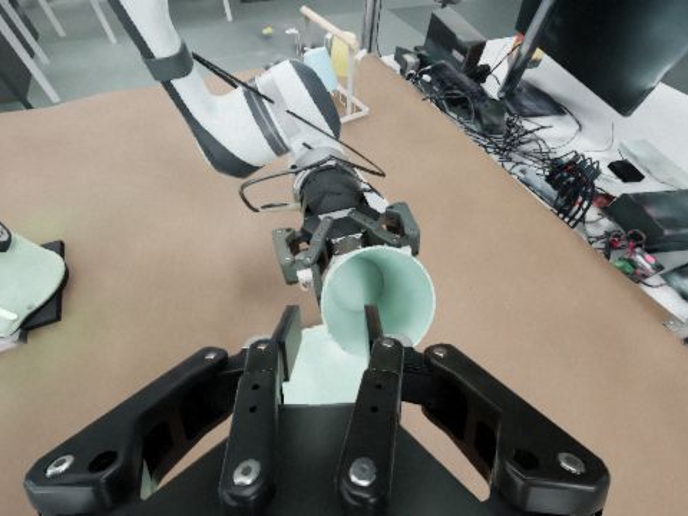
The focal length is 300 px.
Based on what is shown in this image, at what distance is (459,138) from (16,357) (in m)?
0.995

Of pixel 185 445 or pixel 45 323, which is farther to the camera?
pixel 45 323

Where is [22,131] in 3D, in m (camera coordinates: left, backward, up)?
(0.792, -0.726, 0.311)

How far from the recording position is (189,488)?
0.224ft

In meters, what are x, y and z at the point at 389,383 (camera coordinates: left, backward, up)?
(-0.014, -0.091, -0.038)

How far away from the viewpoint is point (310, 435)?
0.080 meters

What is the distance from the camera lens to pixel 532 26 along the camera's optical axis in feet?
2.587

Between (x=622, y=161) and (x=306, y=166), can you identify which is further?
(x=622, y=161)

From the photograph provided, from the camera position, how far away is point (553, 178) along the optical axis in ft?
2.245

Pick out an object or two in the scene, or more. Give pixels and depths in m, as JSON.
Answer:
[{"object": "cup rack", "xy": [317, 20], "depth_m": 0.738}, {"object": "pale grey slab", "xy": [648, 155], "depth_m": 0.808}]

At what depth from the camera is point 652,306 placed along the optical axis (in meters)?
0.541

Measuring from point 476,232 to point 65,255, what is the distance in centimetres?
78.3

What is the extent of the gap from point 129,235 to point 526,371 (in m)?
0.731

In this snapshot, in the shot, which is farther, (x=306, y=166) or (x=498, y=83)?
(x=498, y=83)

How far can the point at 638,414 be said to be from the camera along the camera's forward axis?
1.429 feet

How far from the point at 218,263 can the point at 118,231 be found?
21.6 cm

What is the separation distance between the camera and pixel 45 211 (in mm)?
587

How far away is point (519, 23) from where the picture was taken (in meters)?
1.038
